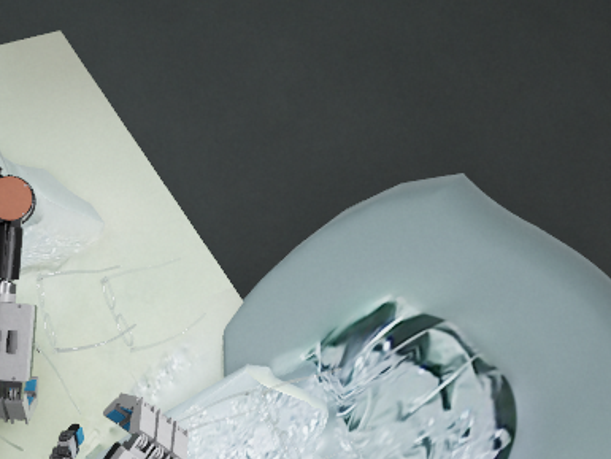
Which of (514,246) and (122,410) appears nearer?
(122,410)

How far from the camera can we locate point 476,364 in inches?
82.74

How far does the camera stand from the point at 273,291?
207.9cm

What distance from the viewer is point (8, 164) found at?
200.8 centimetres

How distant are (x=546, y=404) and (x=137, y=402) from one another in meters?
0.764

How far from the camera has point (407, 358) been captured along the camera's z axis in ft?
6.810

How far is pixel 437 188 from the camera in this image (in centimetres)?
219.2

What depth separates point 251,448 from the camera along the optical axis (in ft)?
6.263

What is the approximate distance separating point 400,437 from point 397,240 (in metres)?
0.349

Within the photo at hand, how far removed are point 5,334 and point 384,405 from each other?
2.220 ft

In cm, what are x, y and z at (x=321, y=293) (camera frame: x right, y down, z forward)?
(2.7, 11.0, 207.4)

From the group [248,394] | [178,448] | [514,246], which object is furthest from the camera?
[514,246]

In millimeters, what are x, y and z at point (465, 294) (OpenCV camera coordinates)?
(279, 114, 2107)

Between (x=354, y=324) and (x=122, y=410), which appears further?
(x=354, y=324)

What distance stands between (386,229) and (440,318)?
18.4 centimetres

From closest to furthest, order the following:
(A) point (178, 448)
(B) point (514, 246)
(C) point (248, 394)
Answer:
(A) point (178, 448) < (C) point (248, 394) < (B) point (514, 246)

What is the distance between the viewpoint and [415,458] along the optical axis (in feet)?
6.593

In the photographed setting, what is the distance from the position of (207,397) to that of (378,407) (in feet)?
0.996

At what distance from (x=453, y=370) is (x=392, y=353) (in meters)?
0.121

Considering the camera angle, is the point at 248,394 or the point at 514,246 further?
the point at 514,246

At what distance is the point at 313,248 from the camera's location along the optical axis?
2.128 m

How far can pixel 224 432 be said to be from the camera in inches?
75.15

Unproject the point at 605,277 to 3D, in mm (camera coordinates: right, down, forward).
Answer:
(535, 86, 2186)
